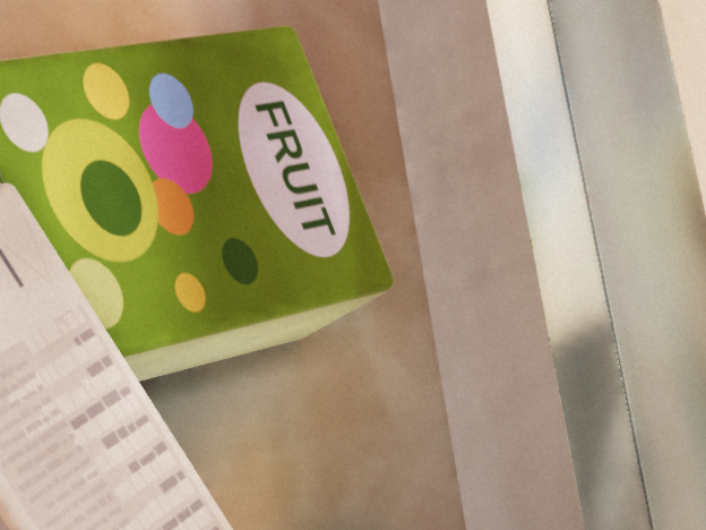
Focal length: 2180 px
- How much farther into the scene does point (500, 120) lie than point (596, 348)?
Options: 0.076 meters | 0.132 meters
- 0.132 meters
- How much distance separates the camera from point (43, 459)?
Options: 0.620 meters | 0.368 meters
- 0.368 meters
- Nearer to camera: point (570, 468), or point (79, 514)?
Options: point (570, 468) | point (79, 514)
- point (79, 514)
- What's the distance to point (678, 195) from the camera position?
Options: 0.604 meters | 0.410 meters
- 0.410 meters
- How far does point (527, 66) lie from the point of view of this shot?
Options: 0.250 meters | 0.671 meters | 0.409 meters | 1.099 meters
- 0.409 meters
